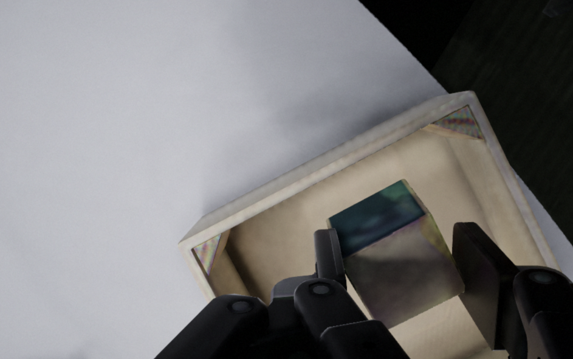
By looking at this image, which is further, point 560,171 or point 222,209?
point 560,171

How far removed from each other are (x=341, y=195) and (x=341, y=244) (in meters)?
0.114

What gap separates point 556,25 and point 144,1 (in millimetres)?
930

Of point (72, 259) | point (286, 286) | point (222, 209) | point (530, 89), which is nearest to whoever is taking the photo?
point (286, 286)

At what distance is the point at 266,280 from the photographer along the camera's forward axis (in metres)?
0.275

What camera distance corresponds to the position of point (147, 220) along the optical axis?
27.8cm

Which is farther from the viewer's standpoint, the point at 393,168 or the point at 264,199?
the point at 393,168

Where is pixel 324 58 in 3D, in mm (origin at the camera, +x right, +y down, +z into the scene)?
(19, -60, 269)

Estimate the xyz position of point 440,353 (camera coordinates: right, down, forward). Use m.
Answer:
(0.079, 0.089, 0.278)

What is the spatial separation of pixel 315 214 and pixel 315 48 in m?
0.082

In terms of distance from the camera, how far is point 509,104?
3.277 feet

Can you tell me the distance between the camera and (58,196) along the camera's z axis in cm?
27.7

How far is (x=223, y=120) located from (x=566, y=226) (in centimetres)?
94.1

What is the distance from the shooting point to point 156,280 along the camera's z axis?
281 millimetres

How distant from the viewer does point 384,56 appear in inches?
10.57

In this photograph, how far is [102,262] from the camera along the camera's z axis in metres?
0.280

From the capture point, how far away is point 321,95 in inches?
10.66
